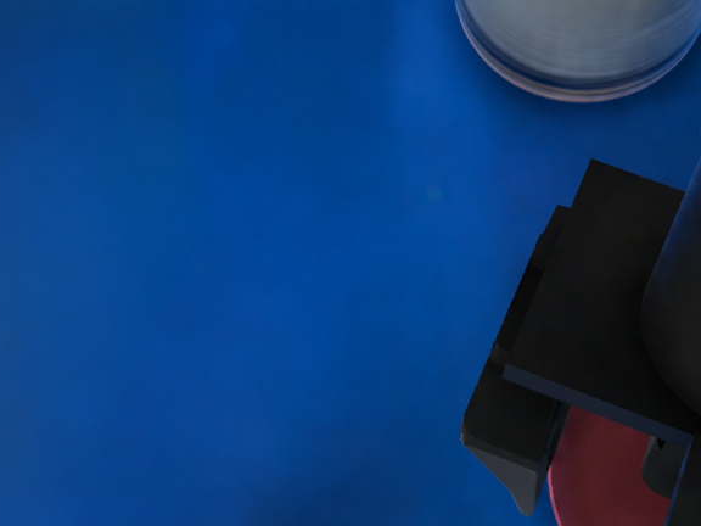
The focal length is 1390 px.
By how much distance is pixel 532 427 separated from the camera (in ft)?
1.057

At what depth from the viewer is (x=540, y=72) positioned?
42.3 centimetres

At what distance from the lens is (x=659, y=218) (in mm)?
326

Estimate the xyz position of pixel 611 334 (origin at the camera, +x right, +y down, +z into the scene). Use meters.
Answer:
(0.057, 0.016, 0.305)

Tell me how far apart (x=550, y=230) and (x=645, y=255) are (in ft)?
0.105

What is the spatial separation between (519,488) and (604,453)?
65mm

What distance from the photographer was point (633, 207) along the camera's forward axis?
1.073 feet

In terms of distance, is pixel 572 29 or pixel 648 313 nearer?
pixel 648 313

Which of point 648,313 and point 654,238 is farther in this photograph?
point 654,238

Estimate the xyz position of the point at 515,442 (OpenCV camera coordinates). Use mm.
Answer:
(38, 41, 319)

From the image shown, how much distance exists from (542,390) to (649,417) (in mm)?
23

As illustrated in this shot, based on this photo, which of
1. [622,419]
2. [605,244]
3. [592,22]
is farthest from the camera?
[592,22]

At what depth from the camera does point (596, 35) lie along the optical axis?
15.56 inches

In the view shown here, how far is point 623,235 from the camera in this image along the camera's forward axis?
322mm

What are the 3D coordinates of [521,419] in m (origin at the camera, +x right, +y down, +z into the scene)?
(0.040, 0.036, 0.323)

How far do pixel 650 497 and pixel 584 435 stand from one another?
0.026 metres

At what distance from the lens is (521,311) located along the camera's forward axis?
1.096 feet

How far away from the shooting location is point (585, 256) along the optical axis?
317 mm

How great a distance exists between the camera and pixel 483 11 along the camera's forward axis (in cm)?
41.5

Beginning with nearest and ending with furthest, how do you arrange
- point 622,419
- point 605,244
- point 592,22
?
point 622,419 → point 605,244 → point 592,22

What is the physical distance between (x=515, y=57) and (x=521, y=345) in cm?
14.6

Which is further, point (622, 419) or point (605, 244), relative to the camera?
point (605, 244)
